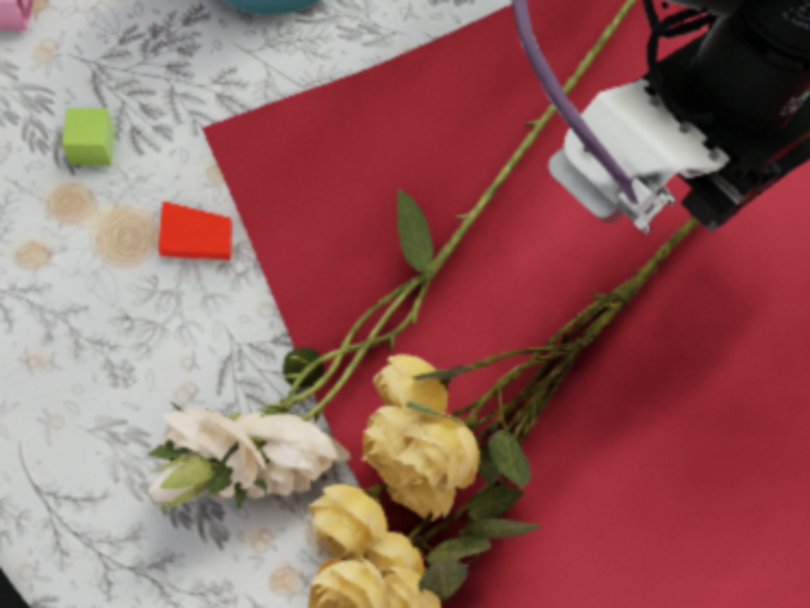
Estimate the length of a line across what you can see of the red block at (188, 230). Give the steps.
True size: about 4.2 cm
Edge pixels: (160, 229), (231, 233)
Apparent size = sqrt((231 - 160)^2 + (233 - 229)^2) = 71 px
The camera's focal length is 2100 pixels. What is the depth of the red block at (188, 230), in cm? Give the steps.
Distance = focal length * true size / apparent size = 2100 * 4.2 / 71 = 124.2 cm
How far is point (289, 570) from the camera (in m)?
1.152
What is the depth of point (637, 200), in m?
0.985
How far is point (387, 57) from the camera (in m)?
1.258
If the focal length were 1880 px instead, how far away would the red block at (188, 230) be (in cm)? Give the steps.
Distance = focal length * true size / apparent size = 1880 * 4.2 / 71 = 111.2 cm
